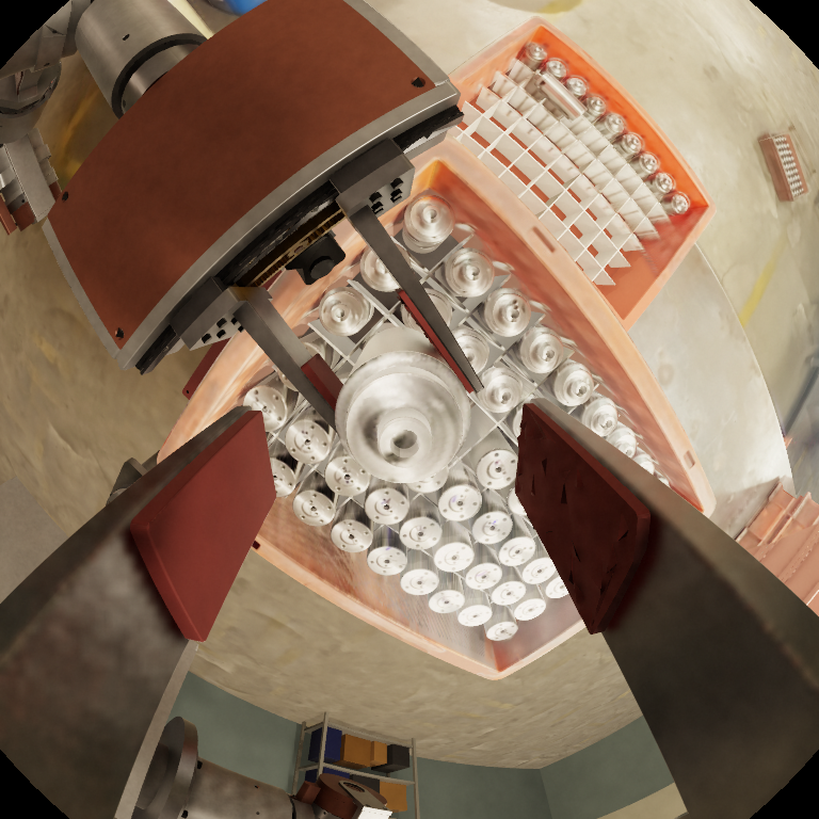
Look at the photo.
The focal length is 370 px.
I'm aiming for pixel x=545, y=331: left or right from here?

Right.

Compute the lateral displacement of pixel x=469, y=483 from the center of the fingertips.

6.2 cm to the right.

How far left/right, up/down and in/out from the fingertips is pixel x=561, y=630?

17.8 cm to the right, 30.4 cm down, 16.4 cm forward.

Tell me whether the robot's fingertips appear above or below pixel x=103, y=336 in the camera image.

Below.

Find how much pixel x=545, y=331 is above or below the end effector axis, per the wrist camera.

0.7 cm up.

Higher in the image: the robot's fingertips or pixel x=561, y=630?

The robot's fingertips.

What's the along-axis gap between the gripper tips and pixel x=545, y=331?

21.1 cm.

